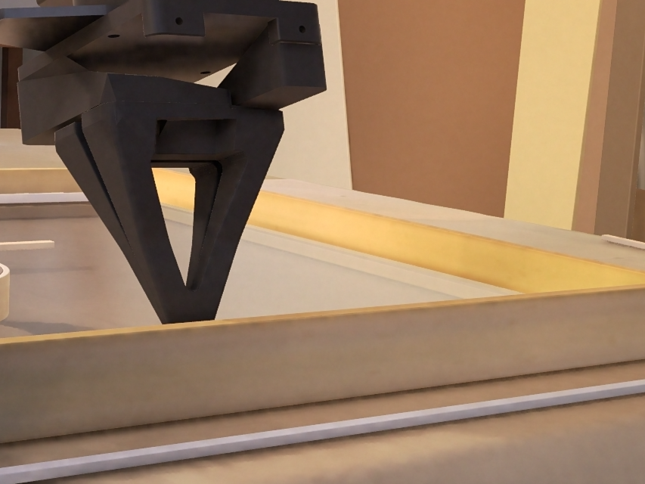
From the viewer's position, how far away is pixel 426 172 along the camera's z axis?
6.487ft

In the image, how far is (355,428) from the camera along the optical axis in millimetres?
447

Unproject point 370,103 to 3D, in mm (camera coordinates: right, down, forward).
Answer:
(70, -204, 2098)

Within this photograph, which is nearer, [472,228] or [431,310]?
[431,310]

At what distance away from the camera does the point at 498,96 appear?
1.888m

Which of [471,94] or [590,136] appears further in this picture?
[471,94]

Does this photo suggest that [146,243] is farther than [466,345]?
No

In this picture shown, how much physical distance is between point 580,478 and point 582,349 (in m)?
0.104

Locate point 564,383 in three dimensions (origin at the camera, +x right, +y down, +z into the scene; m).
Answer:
(0.091, 0.053, 0.538)

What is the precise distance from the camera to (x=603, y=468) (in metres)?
0.470

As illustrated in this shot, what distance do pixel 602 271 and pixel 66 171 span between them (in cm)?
41.0

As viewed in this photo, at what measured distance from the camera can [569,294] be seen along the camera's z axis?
0.550 m

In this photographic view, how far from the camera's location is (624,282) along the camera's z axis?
62.1 centimetres

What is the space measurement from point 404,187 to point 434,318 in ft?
4.931

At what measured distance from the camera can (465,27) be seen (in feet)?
6.433

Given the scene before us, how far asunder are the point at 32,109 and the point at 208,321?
10.0 centimetres

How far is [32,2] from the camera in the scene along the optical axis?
235.4 cm
